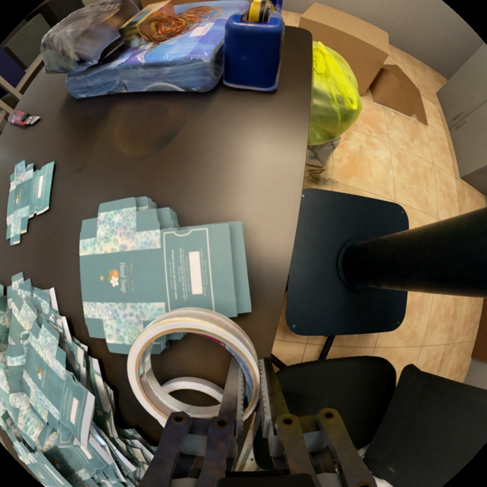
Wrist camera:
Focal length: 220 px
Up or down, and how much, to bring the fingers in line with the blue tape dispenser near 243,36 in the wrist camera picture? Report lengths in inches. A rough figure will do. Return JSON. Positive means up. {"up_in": 12}
